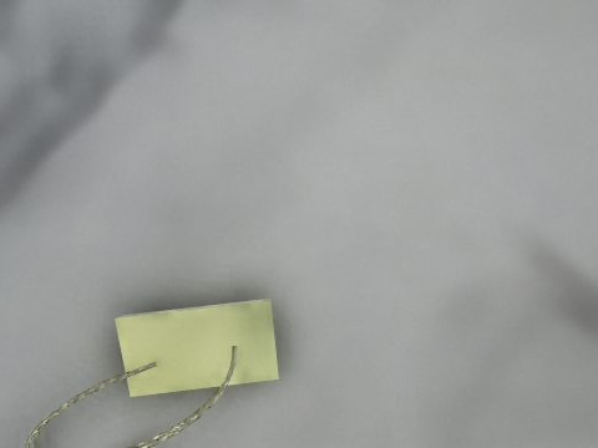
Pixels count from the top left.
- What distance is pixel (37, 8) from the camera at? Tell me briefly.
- The depth is 18.9 centimetres.
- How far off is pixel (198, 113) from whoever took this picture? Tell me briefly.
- It's roughly 19.0 centimetres from the lens.
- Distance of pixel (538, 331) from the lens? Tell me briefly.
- Depth: 19.2 centimetres.
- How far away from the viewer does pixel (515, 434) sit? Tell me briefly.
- Approximately 19.0 centimetres.
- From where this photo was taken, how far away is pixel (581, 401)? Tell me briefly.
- That's 19.1 centimetres.
